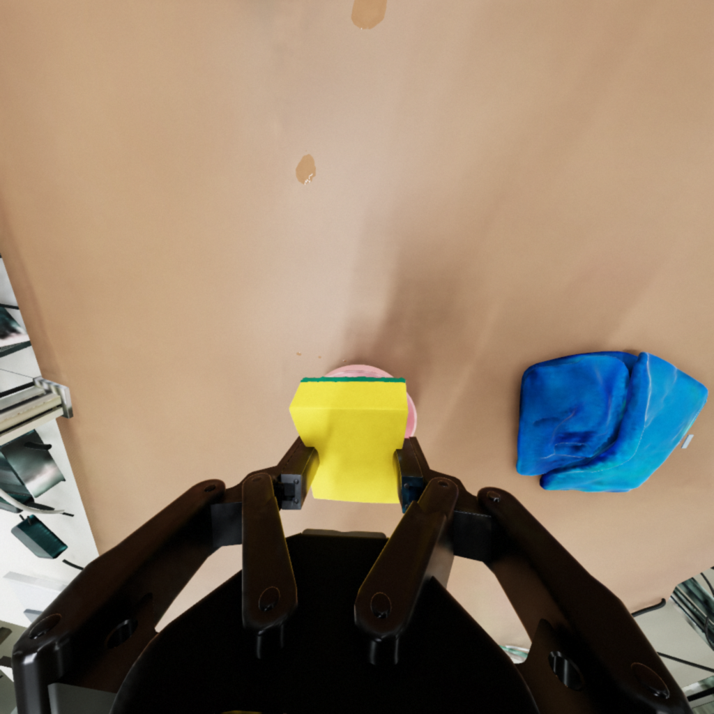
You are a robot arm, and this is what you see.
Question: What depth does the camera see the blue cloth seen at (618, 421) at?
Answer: about 264 mm

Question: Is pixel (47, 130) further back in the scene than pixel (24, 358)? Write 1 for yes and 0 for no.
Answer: 0

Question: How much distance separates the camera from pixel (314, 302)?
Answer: about 267 mm

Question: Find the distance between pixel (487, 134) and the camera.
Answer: about 198 mm

